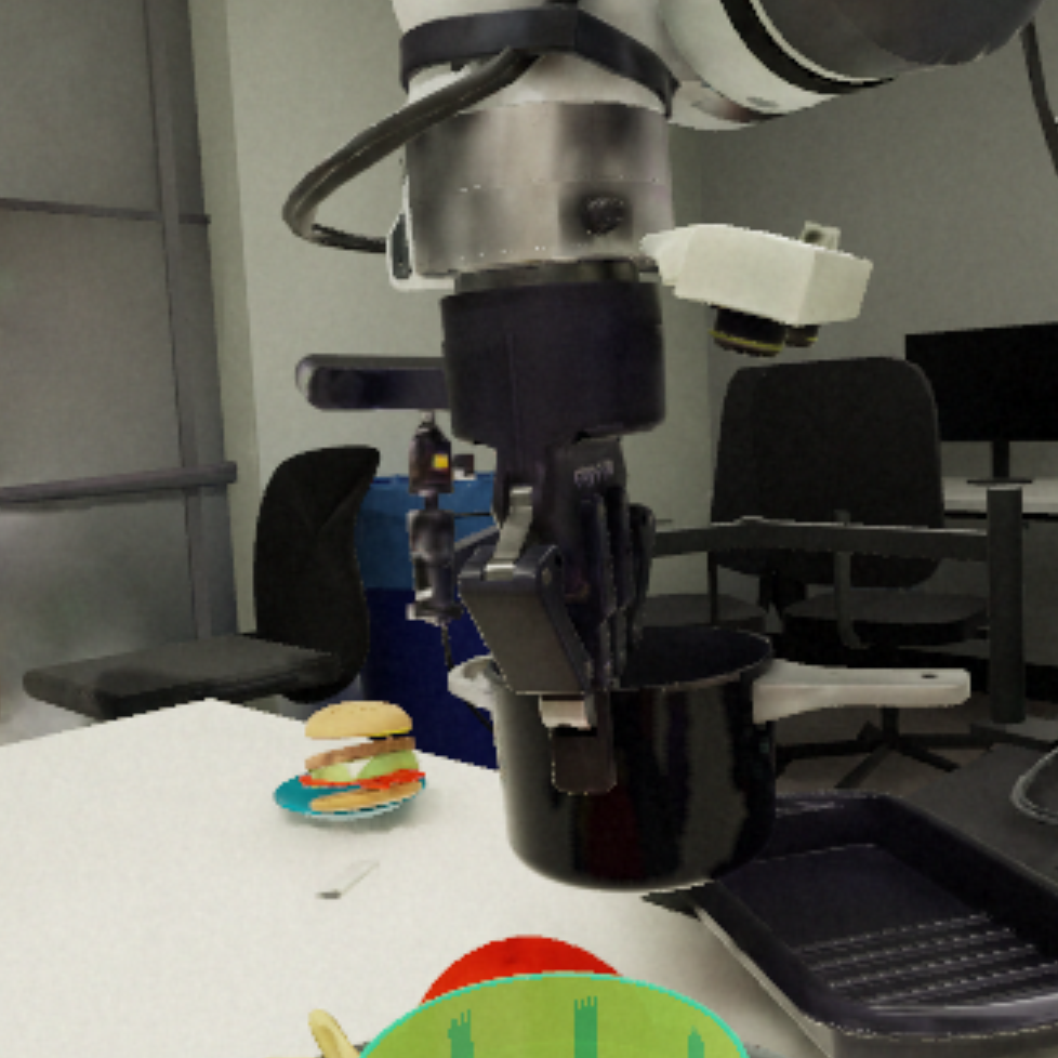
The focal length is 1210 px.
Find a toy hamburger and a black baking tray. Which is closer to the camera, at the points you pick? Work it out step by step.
Toy hamburger: pixel (339, 767), depth ≈ 71.4 cm
Black baking tray: pixel (858, 910), depth ≈ 57.5 cm
Depths: 57.5 < 71.4
Closer to the camera: black baking tray
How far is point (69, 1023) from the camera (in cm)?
50.7
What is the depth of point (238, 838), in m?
0.722
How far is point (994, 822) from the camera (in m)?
0.804
